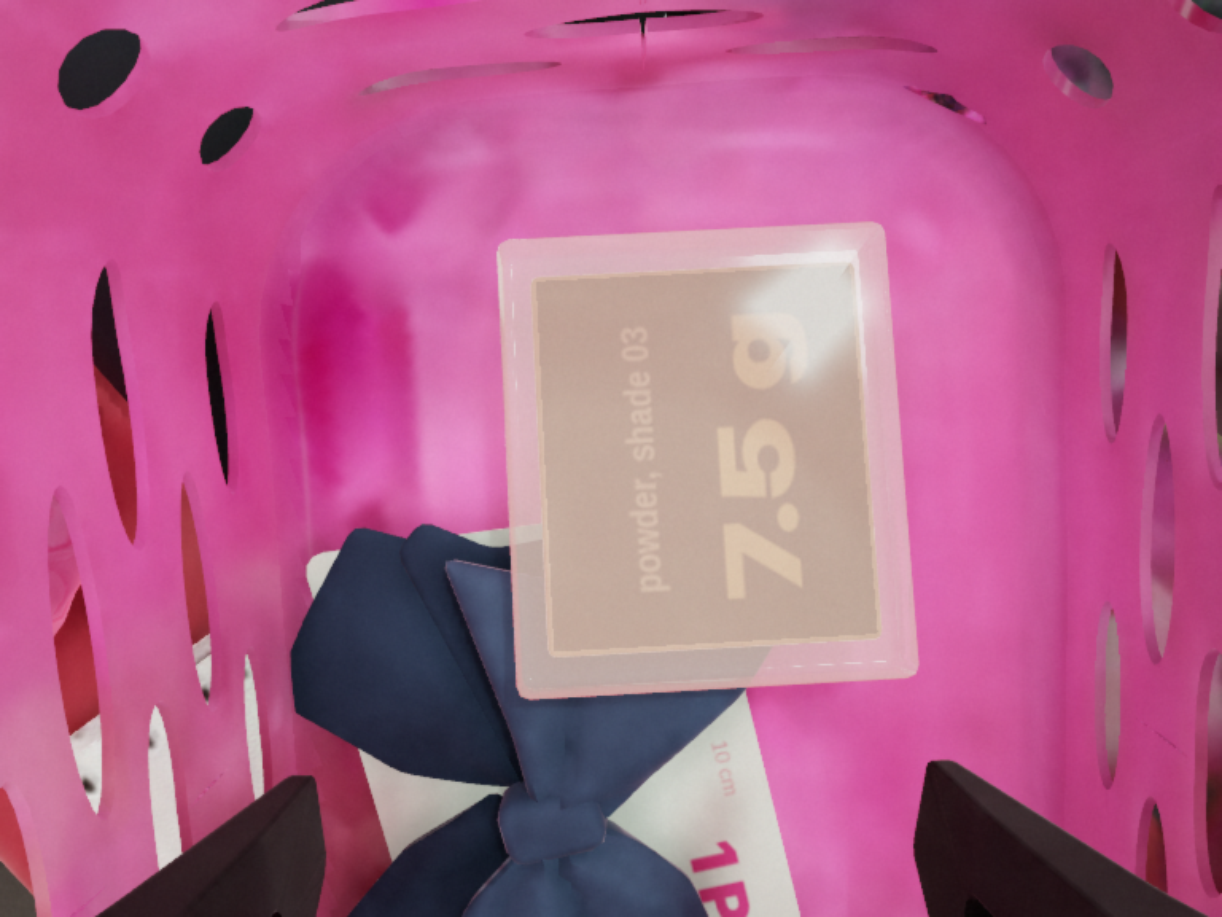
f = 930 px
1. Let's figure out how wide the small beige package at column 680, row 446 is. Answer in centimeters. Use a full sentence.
The breadth of the small beige package at column 680, row 446 is about 6.1 centimeters.
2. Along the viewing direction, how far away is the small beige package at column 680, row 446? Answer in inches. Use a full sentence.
The depth of the small beige package at column 680, row 446 is 5.7 inches.
